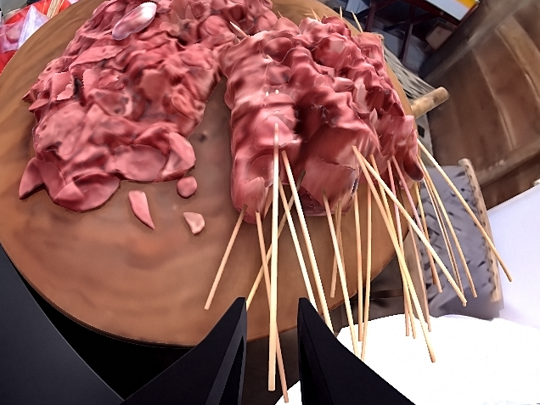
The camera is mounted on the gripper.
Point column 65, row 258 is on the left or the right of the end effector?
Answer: I'd say left.
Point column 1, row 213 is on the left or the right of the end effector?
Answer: I'd say left.
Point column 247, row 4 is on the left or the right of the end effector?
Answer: I'd say left.
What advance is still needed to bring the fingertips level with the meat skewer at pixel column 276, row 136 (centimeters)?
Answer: 9.4 cm ahead.
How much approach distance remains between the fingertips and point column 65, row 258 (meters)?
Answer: Looks like 0.048 m.
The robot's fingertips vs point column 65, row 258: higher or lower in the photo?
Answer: In the photo, the robot's fingertips appear lower than point column 65, row 258.
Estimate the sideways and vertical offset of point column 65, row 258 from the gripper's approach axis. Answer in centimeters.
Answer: It's 14.3 cm left and 1.9 cm down in the gripper's frame.
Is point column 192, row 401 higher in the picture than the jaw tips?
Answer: No.
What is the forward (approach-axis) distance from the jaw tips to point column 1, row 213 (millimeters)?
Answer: Close to 54 mm.
